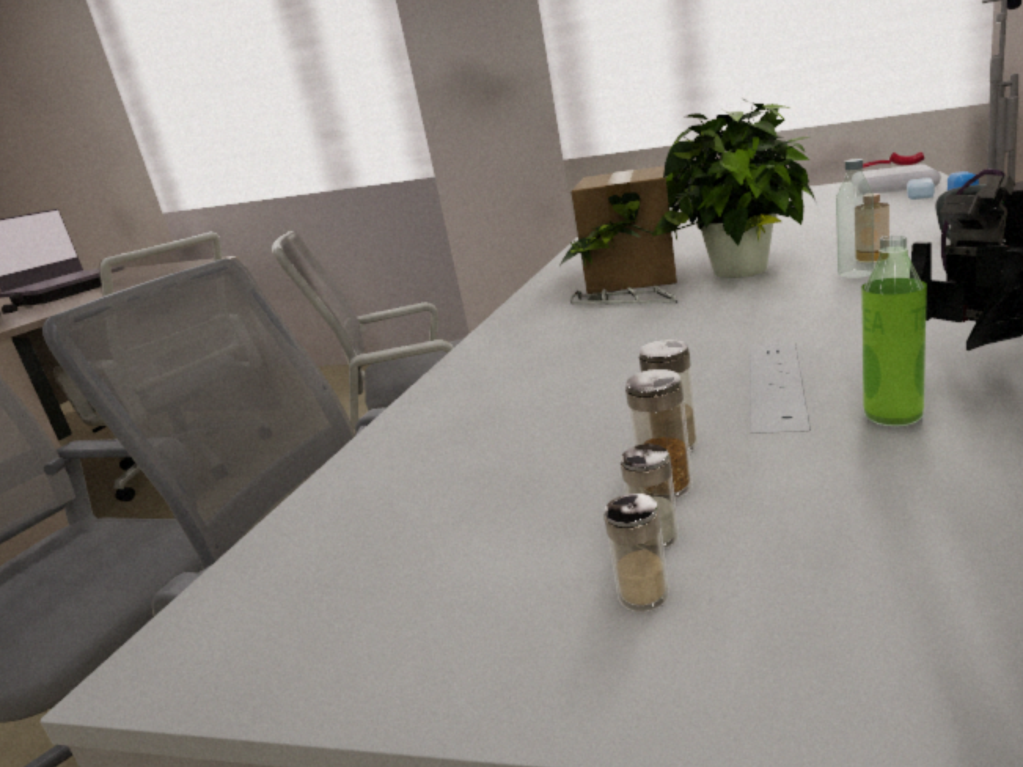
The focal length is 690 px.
(1) How long is the green drink bottle at pixel [904, 289] (cm)?
Solution: 21.1 cm.
